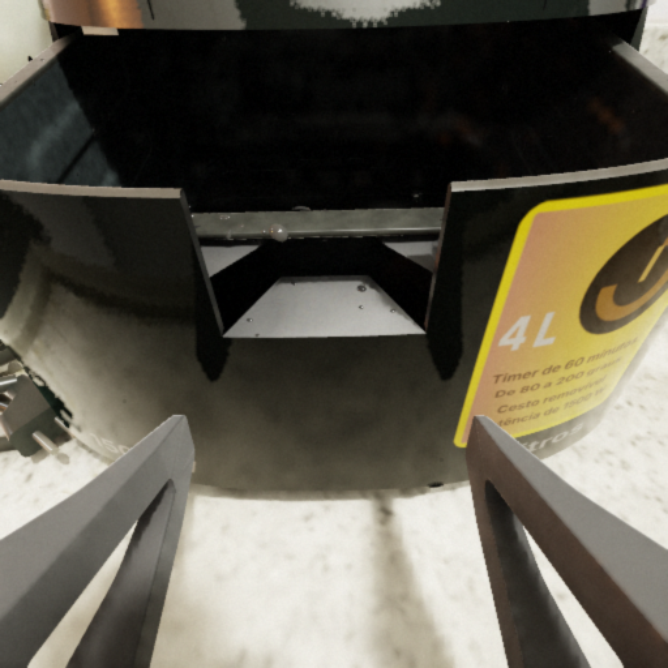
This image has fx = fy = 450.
Pixel (309, 549) from pixel (264, 91), distance, in cm?
Answer: 26.7 centimeters
Pixel (127, 341) from pixel (316, 227), distance, in cm?
Answer: 5.2 centimeters
Pixel (436, 91) from pixel (429, 461), distance, in cm?
Answer: 24.5 centimeters
checking depth order, pixel (436, 91) or pixel (127, 341) nearer the camera?
Answer: pixel (127, 341)
Give the depth of pixel (316, 227) relative to the camera. Report lengths in cm.
Answer: 9.7 centimeters
